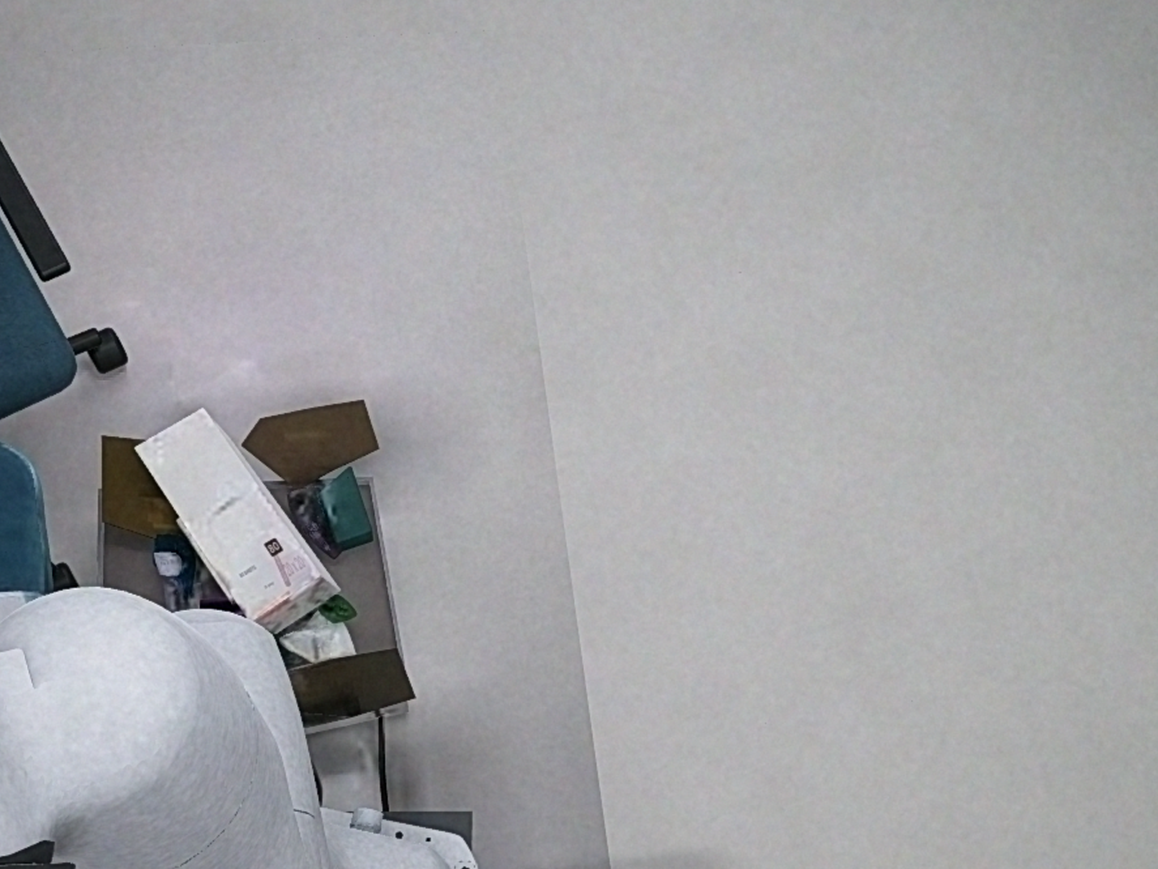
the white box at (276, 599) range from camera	1.67 m
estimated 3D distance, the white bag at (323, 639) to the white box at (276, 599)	0.08 m
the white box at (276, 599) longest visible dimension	0.26 m
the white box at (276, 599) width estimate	0.10 m
